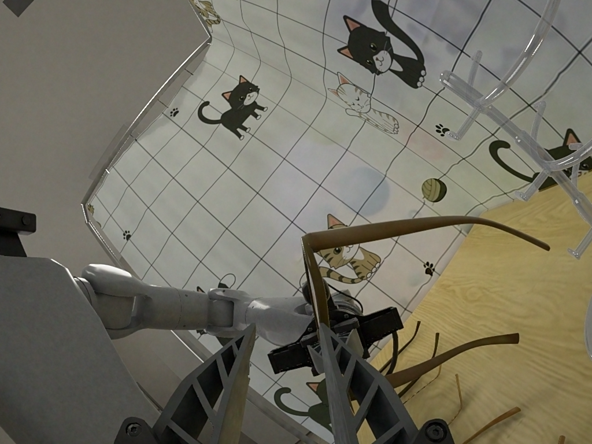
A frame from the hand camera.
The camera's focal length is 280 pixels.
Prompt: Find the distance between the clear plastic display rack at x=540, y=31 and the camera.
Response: 70 millimeters.

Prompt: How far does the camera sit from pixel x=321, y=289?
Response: 111 millimeters.

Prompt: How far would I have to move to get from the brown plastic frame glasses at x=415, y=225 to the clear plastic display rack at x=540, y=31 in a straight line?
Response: 113 millimeters.

